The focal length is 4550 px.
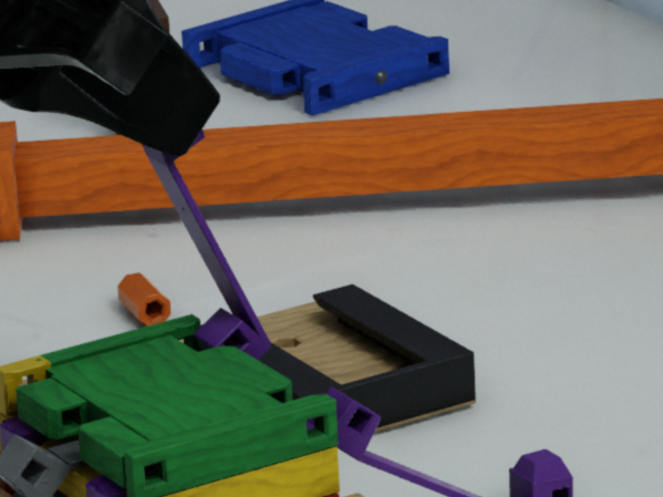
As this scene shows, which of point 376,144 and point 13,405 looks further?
point 376,144

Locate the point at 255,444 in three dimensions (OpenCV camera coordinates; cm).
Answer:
(-2.2, 5.6, 130.8)

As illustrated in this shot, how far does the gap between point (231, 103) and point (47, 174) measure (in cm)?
14.9

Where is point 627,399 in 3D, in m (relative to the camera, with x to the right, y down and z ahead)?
(0.096, 0.049, 1.474)

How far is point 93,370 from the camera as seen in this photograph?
4.436ft

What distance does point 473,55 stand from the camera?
1799 mm

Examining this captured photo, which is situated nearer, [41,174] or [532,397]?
[532,397]

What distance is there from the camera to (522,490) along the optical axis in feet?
4.54

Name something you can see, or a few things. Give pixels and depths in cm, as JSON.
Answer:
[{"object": "green block", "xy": [214, 422], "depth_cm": 131.1}, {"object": "yellow block", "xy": [261, 483], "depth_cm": 131.3}, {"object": "blue block", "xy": [356, 68], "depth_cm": 174.7}]

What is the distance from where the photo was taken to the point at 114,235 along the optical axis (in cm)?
163.3

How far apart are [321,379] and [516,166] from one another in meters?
0.20

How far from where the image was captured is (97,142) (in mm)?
1639

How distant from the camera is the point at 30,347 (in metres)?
1.54

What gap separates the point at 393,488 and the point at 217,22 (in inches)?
16.71

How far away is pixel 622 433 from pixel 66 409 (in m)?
0.21

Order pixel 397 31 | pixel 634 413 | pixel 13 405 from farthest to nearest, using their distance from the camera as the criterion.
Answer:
pixel 397 31 → pixel 634 413 → pixel 13 405

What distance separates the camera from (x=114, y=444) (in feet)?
4.27

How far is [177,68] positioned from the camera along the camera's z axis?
1322 mm
